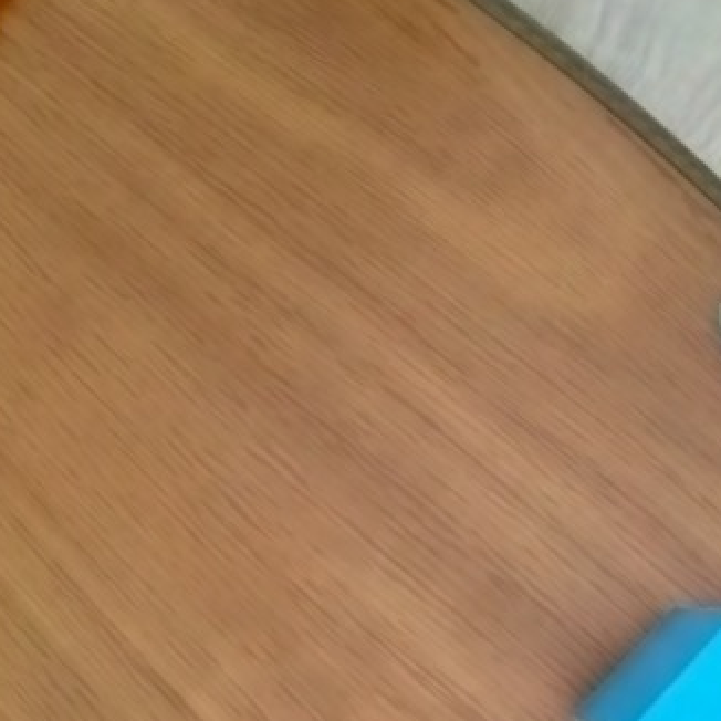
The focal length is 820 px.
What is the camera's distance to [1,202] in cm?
17.1

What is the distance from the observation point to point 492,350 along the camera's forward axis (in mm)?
159

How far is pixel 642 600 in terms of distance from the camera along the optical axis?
14.6 centimetres

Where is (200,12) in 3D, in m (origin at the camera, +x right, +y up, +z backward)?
(-0.038, 0.084, -0.183)

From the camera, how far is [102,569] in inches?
5.89

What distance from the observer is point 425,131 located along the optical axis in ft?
0.566

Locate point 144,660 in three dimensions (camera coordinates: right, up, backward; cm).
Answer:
(-4.2, -5.6, -14.5)

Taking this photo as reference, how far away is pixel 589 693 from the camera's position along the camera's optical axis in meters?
0.141

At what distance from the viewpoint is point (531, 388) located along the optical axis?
157 millimetres

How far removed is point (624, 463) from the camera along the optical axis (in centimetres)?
15.3

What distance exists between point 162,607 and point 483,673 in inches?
2.44

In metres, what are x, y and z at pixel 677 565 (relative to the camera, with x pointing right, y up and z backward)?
(0.062, -0.038, -0.147)

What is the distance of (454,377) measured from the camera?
0.518ft
